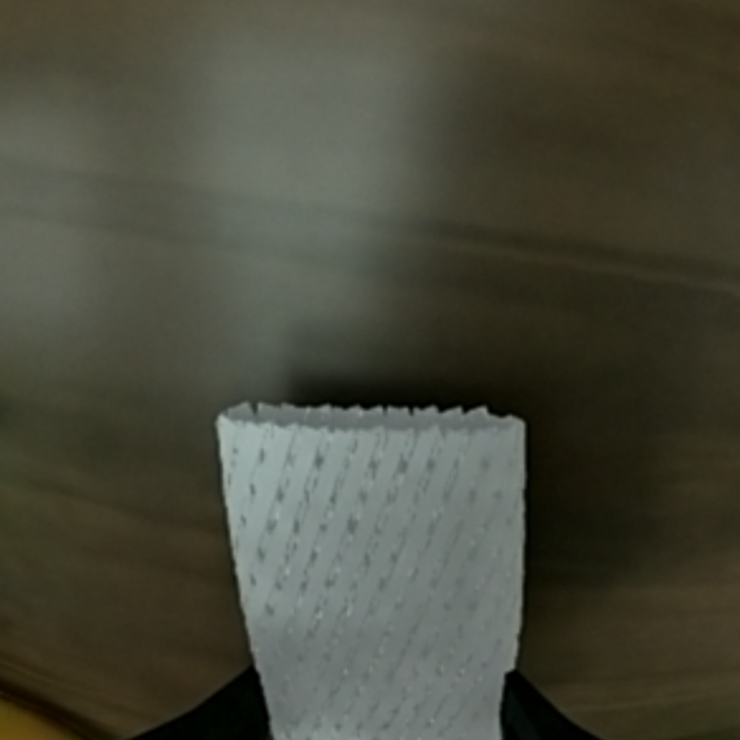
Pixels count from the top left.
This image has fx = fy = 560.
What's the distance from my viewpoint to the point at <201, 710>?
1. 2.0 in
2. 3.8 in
2. 3.8 in
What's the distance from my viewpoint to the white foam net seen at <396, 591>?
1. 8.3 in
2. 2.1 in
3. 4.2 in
3. 4.2 in
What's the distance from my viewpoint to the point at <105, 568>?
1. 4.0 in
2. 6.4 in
2. 6.4 in
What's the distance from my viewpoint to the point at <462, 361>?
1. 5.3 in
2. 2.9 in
1. 5.3 in
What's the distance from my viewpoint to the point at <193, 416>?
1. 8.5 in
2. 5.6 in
2. 5.6 in
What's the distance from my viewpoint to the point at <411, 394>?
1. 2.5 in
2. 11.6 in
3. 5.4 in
3. 5.4 in
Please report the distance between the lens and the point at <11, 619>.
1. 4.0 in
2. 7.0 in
2. 7.0 in
